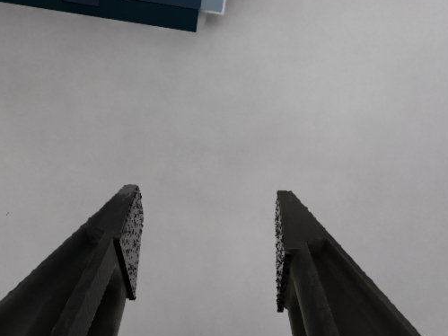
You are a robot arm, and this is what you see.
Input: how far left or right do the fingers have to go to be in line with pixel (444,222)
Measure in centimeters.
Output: 15.7 right
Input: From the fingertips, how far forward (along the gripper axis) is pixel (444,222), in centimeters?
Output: 13.2
